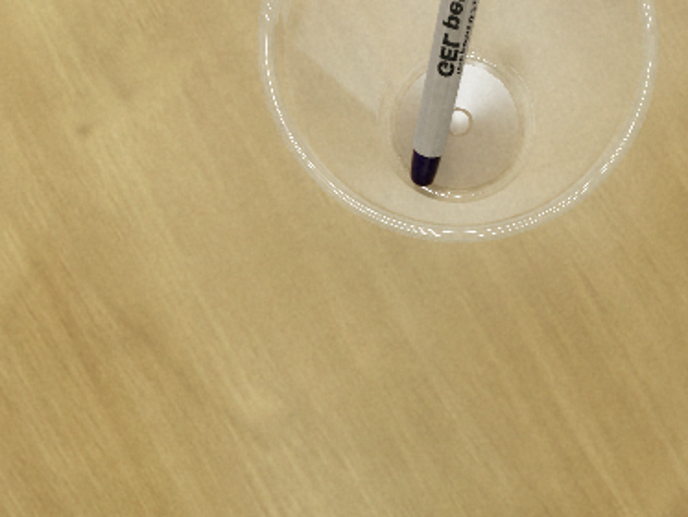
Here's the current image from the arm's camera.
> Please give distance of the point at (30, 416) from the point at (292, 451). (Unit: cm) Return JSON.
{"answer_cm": 8.9}
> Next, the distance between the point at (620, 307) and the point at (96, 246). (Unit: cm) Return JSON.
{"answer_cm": 18.0}
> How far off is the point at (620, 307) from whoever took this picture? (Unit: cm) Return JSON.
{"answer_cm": 25.5}
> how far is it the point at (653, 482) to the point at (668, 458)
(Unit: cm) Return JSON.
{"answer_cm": 1.0}
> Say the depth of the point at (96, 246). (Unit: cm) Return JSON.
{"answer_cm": 28.3}
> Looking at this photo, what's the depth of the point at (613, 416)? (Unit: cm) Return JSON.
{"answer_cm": 25.2}
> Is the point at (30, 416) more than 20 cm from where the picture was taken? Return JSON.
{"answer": true}
